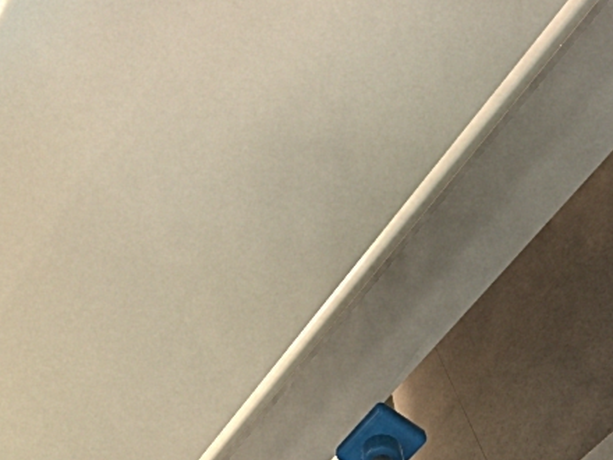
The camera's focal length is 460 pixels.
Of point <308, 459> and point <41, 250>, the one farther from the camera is point <308, 459>.
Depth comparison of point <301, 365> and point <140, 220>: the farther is point <301, 365>.
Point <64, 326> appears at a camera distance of 25 cm.
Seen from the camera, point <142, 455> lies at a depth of 26 cm.
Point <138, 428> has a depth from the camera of 26 cm.
